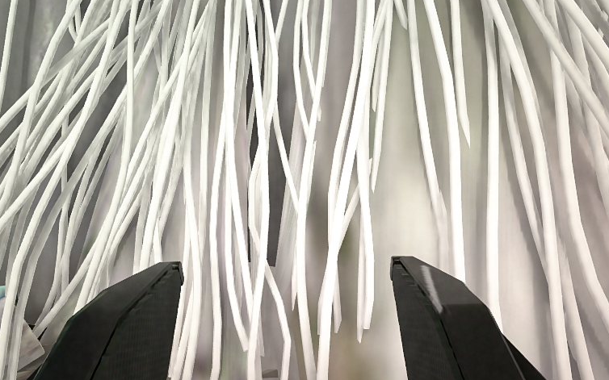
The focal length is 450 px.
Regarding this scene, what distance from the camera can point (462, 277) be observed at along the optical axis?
133 millimetres

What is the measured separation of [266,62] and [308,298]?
0.132m

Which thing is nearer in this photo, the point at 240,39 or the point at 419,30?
the point at 419,30

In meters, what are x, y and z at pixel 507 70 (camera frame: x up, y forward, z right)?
(0.043, 0.160, 0.072)

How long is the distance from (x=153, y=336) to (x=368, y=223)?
10.6cm

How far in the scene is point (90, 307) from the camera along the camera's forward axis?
2.72 inches

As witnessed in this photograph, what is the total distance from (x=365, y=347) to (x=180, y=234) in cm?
10.7

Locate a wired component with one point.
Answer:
(308, 347)

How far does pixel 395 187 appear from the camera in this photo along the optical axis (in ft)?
0.583

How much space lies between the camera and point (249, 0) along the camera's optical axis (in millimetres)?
214

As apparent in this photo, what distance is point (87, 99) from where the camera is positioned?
0.191m

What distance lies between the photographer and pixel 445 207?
162mm

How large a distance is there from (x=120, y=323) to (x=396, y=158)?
135 millimetres

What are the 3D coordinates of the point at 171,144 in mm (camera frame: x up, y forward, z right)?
(17, 165, -49)

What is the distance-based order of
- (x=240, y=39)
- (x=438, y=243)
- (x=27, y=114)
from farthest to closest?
(x=240, y=39) > (x=27, y=114) > (x=438, y=243)

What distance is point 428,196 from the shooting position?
0.167m

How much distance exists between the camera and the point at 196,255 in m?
0.168

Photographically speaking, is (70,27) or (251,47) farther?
(70,27)
